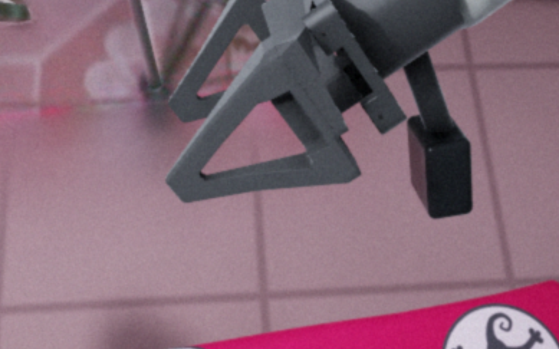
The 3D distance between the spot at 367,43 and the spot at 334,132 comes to 5.1 cm.
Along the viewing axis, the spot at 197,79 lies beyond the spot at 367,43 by 7.6 cm.
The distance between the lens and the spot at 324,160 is 35.1 cm.
